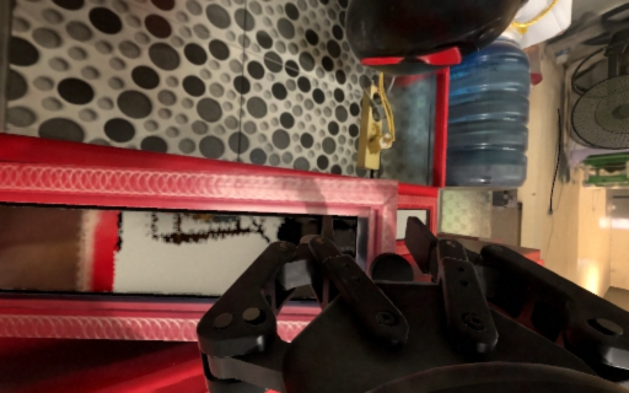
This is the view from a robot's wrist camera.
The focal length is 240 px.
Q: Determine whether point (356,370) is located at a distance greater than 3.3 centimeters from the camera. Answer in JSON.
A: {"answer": true}
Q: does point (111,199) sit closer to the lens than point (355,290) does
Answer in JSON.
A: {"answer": false}
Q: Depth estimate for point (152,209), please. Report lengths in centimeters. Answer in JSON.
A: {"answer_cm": 17.1}
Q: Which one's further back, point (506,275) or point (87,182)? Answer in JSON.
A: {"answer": "point (87,182)"}
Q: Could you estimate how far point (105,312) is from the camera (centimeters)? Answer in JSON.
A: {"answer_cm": 16.3}
